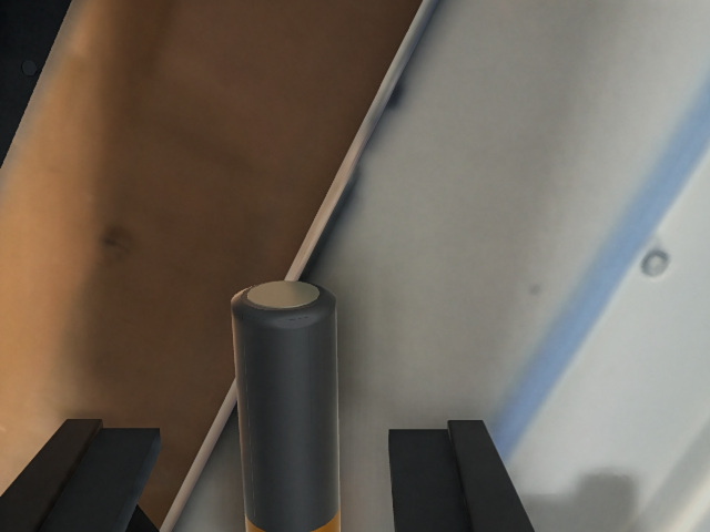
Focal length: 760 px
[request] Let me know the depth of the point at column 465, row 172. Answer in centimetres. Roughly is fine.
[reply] around 10 cm
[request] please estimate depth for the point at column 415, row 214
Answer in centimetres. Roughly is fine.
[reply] around 10 cm
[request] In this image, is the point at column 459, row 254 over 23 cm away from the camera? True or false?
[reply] false
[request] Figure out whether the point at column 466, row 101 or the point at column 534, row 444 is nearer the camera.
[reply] the point at column 466, row 101
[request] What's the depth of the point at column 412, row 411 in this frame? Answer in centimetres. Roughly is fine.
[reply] around 11 cm
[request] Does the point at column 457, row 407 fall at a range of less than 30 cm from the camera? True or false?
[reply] true
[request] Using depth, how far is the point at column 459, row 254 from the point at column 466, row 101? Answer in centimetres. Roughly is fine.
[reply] around 2 cm
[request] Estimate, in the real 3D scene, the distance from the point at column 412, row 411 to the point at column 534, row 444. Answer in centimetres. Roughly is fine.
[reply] around 2 cm
